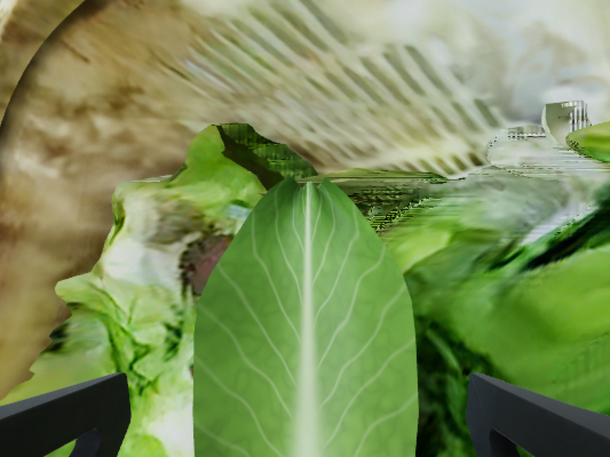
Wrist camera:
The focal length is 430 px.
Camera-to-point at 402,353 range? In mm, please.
147 mm
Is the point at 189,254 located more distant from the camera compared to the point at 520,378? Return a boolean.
true
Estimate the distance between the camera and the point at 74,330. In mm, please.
218 mm
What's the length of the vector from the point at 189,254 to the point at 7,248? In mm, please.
86 mm
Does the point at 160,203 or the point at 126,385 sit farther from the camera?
the point at 160,203
